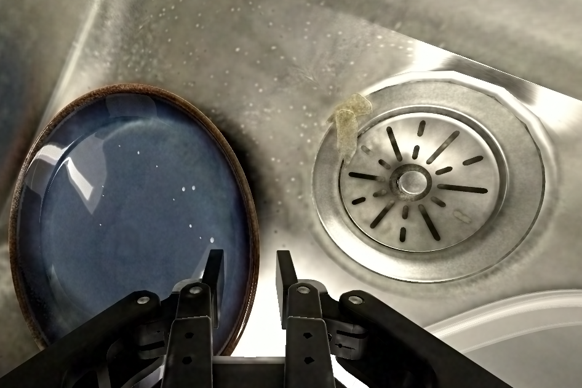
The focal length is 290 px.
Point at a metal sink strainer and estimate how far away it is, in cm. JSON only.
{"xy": [418, 205], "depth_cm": 18.2}
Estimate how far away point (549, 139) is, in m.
0.143
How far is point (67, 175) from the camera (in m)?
0.237
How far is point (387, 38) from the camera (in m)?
0.166
